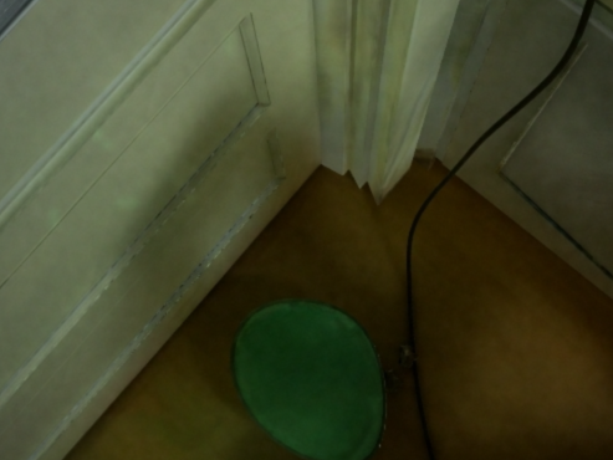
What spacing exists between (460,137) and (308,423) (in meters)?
0.515

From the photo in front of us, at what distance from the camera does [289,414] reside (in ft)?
4.736

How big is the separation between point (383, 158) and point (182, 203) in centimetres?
39.3

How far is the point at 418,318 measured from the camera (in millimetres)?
1698

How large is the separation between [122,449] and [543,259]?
0.854m

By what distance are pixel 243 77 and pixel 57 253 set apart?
0.301 m

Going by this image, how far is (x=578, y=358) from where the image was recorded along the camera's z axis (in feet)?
5.488

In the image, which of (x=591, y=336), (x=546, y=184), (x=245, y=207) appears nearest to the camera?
(x=546, y=184)

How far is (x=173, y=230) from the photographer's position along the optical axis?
1245 millimetres

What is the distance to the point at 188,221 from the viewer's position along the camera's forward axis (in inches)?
50.20

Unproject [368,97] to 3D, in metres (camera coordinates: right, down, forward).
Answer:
(0.085, -0.182, 1.255)

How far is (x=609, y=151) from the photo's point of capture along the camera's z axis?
1132mm

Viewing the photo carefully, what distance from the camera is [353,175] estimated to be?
1.747 meters

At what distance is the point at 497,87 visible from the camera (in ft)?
3.977

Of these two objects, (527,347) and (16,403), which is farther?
(527,347)

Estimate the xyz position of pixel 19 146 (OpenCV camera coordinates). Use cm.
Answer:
(-23.7, -6.9, 75.7)

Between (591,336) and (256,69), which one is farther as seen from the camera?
(591,336)

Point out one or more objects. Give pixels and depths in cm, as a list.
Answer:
- black cord (500, 121): 113.4 cm
- green-topped cylinder (320, 389): 145.0 cm
